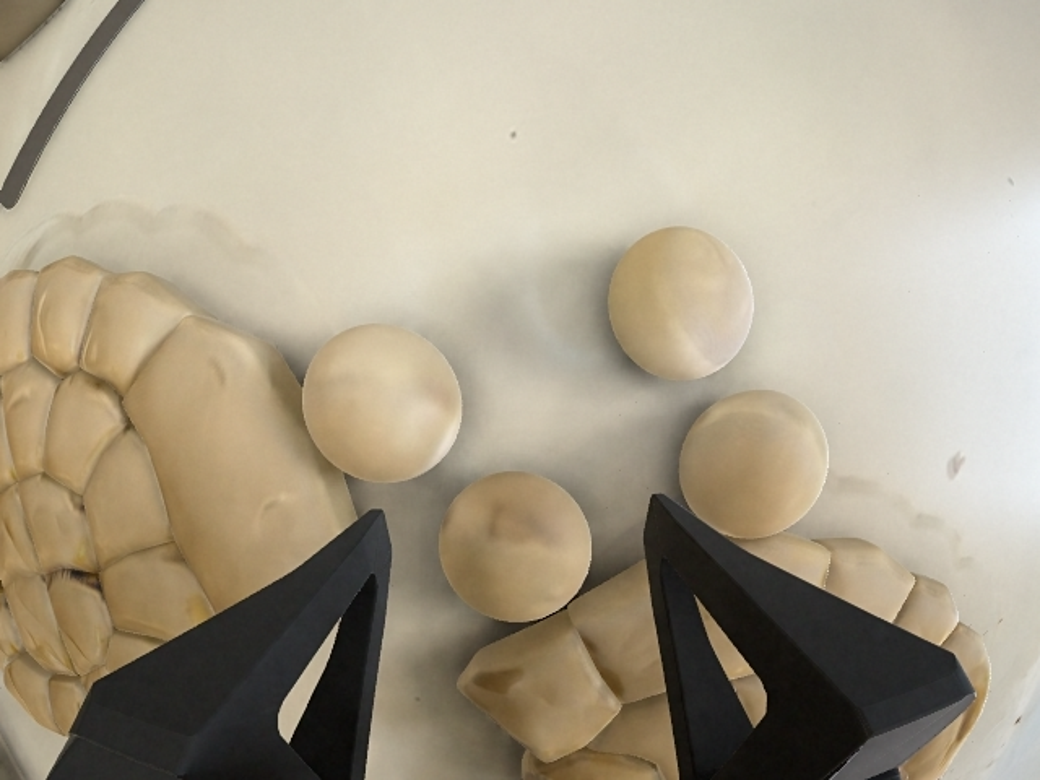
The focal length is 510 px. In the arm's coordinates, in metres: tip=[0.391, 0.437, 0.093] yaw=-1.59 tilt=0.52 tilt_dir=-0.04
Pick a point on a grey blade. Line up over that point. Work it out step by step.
Grey blade: pixel (43, 130)
Going straight down, the gripper lands at: (514, 496)
Error right in the picture ≈ -0.274 m
Error up in the picture ≈ 0.184 m
Picture right, in the arm's axes = (cos(yaw), sin(yaw)) = (cos(-1.59), sin(-1.59)) = (-0.019, -1.000)
Picture up, in the arm's axes = (-sin(yaw), cos(yaw)) = (1.000, -0.019)
Move = error right * picture right + error up * picture up = -0.274 * (-0.019, -1.000) + 0.184 * (1.000, -0.019) = (0.189, 0.271) m
Goal = tip + move = (0.391, 0.437) + (0.189, 0.271) = (0.580, 0.708) m
Distance to move = sqrt(0.189^2 + 0.271^2) = 0.330 m
Lined up before moving (within 0.02 m)? 0.330 >= 0.02, so no
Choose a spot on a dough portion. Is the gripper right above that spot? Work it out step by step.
Dough portion: pixel (166, 592)
Going straight down, the gripper lands at: (514, 496)
Error right in the picture ≈ -0.126 m
Error up in the picture ≈ -0.040 m
Picture right, in the arm's axes = (cos(yaw), sin(yaw)) = (cos(-1.59), sin(-1.59)) = (-0.019, -1.000)
Picture up, in the arm's axes = (-sin(yaw), cos(yaw)) = (1.000, -0.019)
Move = error right * picture right + error up * picture up = -0.126 * (-0.019, -1.000) + (-0.040) * (1.000, -0.019) = (-0.038, 0.127) m
Goal = tip + move = (0.391, 0.437) + (-0.038, 0.127) = (0.353, 0.564) m
Distance to move = sqrt((-0.038)^2 + 0.127^2) = 0.133 m
Lined up (within 0.02 m)? 0.133 >= 0.02, so no
